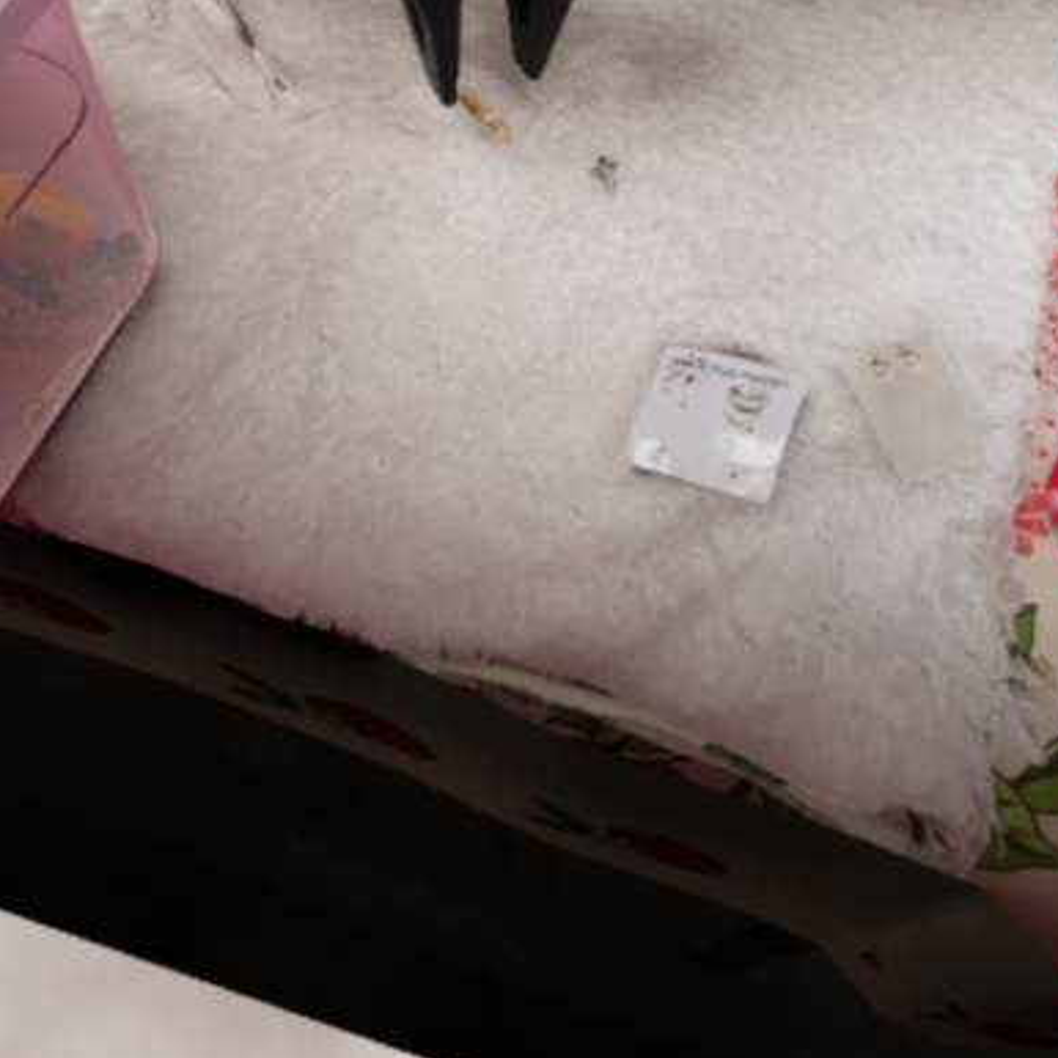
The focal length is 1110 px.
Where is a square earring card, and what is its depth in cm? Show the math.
Location: (718, 430)
Opposite edges: (646, 398), (785, 445)
Size in the image = √((785 − 646)² + (445 − 398)²) = 147 px
Actual size ≈ 3.9 cm
Distance from the camera = focal length × actual size / size in the image = 1110 × 3.9 / 147 = 29.4 cm
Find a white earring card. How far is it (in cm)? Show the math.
Location: (905, 421)
Opposite edges: (885, 343), (942, 475)
Size in the image = √((942 − 885)² + (475 − 343)²) = 144 px
Actual size ≈ 4.0 cm
Distance from the camera = focal length × actual size / size in the image = 1110 × 4.0 / 144 = 30.8 cm
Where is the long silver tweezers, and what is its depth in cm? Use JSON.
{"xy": [226, 26], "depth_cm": 35.0}
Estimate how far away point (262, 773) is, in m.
0.96
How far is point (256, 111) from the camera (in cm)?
34.4
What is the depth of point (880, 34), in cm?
37.6
